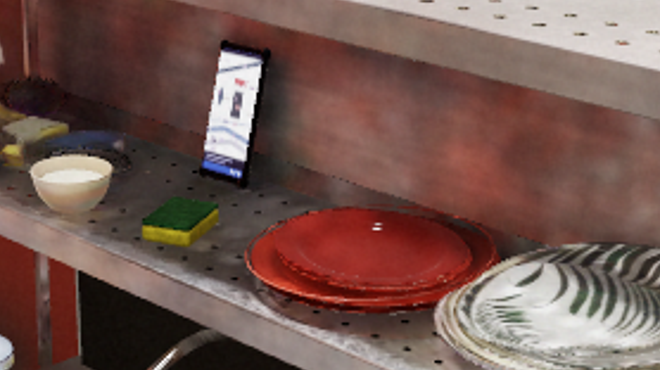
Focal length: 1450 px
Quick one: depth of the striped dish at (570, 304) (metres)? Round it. Looks like 1.3 m.
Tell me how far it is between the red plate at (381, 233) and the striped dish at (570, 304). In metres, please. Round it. It's about 0.3 m.
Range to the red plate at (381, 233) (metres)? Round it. Maybe 1.5 m.
